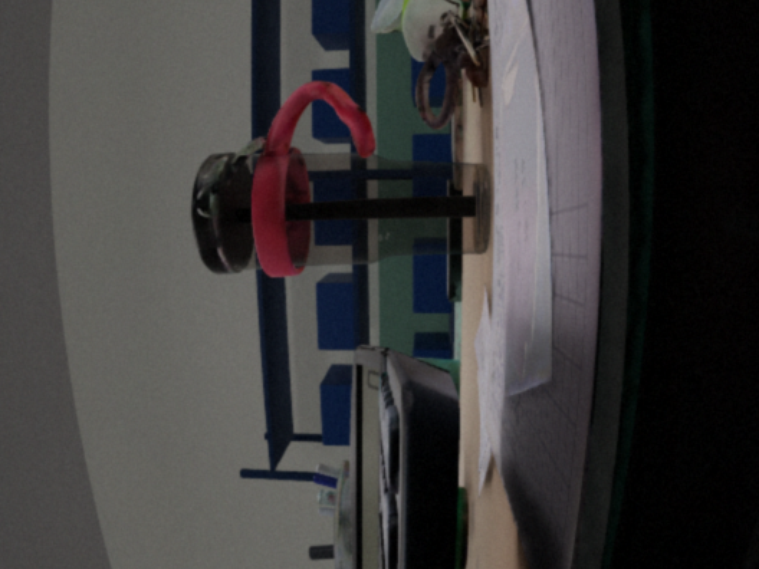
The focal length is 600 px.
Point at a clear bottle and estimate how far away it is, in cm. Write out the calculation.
Position in the image: (262, 220)
Endpoints: (217, 188), (441, 162)
Size in the image = √((441 - 217)² + (188 - 162)²) = 226 px
Physical size ≈ 15.3 cm
Distance from the camera = focal length × physical size / size in the image = 600 × 15.3 / 226 = 40.6 cm
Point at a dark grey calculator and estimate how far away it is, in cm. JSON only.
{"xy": [413, 497], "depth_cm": 11.6}
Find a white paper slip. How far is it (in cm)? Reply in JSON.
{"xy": [519, 82], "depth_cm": 19.3}
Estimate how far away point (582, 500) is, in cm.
11.9
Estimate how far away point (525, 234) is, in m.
0.196
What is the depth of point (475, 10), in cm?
33.3
